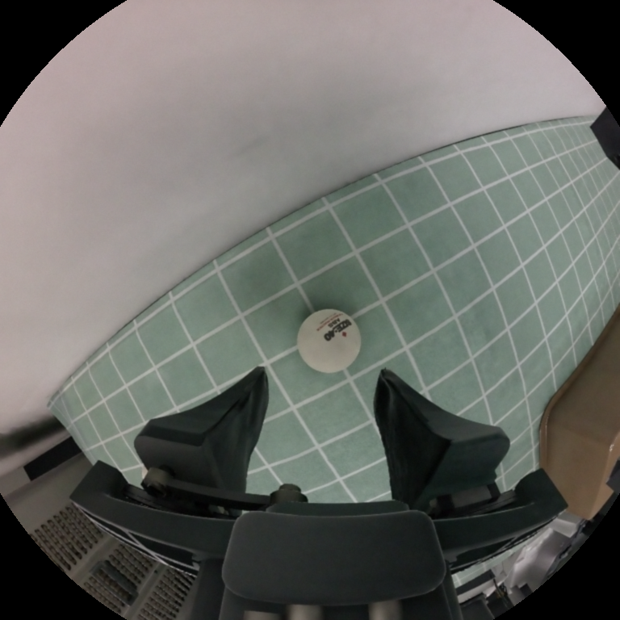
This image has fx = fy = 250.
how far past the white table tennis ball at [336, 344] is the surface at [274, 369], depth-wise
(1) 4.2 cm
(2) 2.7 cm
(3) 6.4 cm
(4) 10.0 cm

1

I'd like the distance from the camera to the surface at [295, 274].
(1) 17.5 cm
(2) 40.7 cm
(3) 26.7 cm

1

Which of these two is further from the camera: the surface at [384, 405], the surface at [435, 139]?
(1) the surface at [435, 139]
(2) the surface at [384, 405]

1

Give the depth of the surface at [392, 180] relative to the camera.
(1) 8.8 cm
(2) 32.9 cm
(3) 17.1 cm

3

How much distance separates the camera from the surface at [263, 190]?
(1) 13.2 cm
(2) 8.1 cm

1

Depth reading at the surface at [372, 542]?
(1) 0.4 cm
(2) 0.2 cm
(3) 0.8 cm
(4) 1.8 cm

4

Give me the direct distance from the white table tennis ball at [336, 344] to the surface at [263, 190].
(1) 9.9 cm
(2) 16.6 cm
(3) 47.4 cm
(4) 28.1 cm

1

